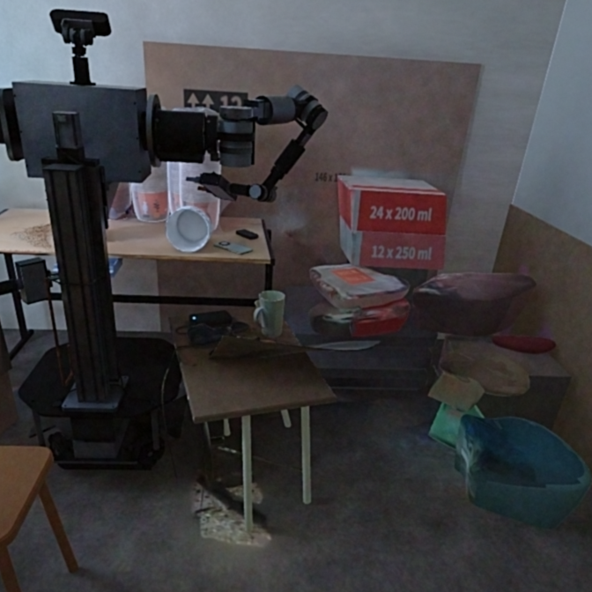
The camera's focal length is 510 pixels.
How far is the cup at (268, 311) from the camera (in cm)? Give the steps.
Real size ≈ 16.3 cm
Edges: (266, 336), (270, 290)
Size in the image = √((270 − 266)² + (336 − 290)²) = 46 px
Depth = focal length × real size / size in the image = 510 × 16.3 / 46 = 180.7 cm
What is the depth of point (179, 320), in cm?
189.3
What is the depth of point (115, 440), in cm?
168.2
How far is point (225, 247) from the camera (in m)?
2.04
